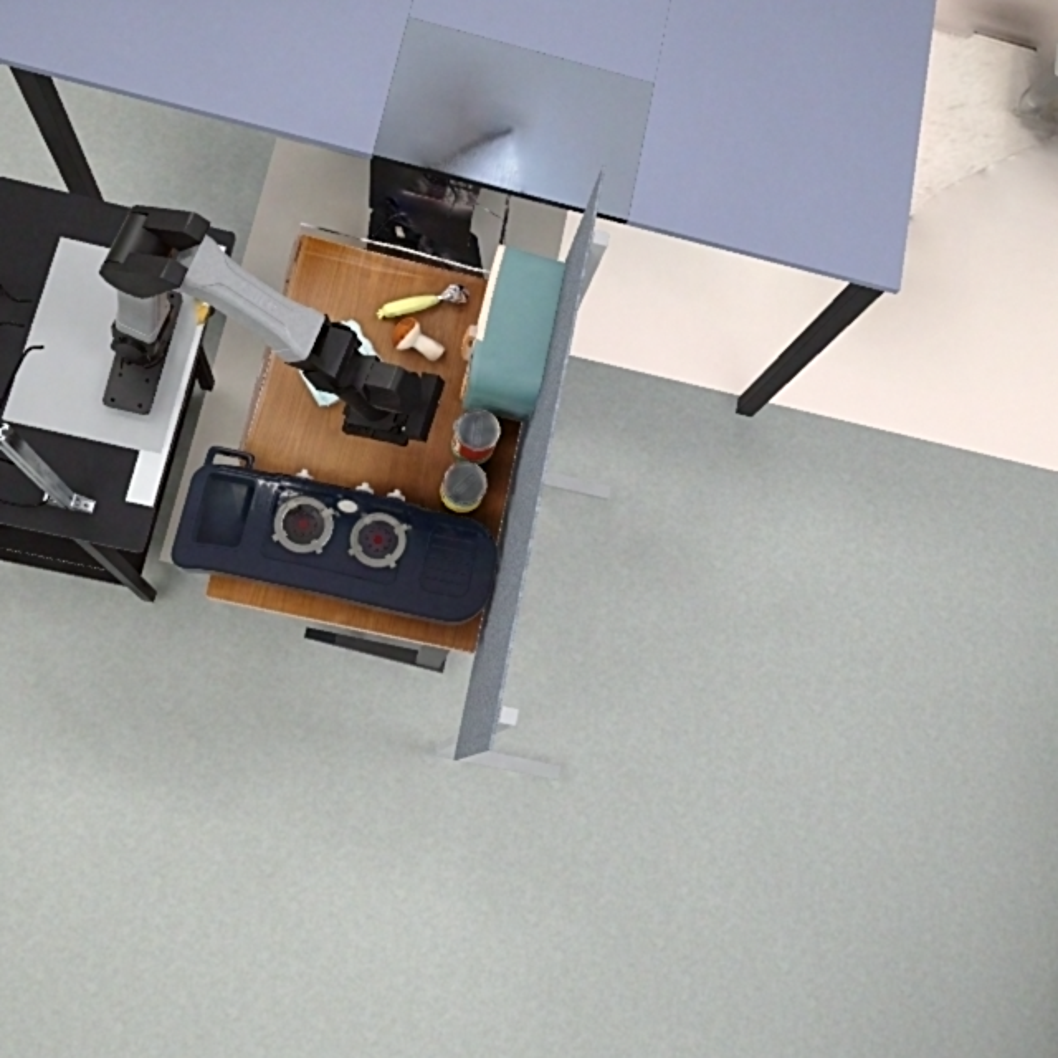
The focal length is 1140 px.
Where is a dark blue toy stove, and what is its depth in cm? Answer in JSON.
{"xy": [458, 554], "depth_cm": 169.1}
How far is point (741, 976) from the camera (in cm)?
232.0
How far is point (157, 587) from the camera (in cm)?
232.2
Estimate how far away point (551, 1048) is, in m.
2.236
